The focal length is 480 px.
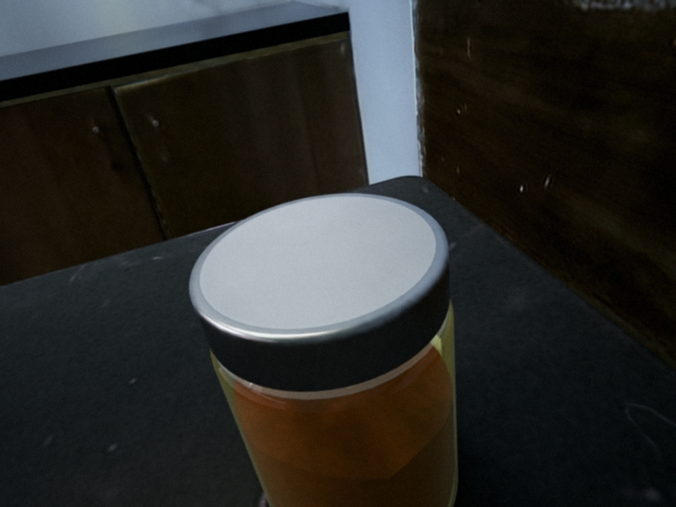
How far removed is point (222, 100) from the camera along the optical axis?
1.13 metres

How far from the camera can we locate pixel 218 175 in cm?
121.4

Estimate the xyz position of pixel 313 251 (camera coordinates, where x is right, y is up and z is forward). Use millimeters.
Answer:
(-7, 1, 145)

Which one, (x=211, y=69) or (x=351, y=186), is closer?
(x=211, y=69)

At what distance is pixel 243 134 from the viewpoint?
1.18 metres

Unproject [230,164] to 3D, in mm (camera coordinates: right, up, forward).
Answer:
(-270, 224, 1209)

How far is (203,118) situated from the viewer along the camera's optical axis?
1138 mm

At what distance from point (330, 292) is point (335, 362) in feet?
0.06

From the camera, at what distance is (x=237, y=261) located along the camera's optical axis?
0.15 m

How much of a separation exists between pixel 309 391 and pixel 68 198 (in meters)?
1.22

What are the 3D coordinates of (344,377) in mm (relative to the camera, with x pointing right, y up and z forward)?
(2, -31, 120)

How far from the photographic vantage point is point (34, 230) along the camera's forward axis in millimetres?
1162

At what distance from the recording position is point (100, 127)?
3.575 feet

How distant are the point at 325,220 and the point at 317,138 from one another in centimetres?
111.3

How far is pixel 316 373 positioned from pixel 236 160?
3.766 ft

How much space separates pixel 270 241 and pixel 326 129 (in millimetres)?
1121

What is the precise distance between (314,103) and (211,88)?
9.76 inches

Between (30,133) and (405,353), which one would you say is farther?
(30,133)

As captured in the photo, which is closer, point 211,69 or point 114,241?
point 211,69

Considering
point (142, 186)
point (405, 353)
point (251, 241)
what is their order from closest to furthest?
point (405, 353) < point (251, 241) < point (142, 186)

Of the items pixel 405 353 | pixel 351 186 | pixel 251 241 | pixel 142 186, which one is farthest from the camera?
pixel 351 186

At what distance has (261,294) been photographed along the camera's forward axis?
0.13 meters

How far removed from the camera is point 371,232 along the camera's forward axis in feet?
0.49
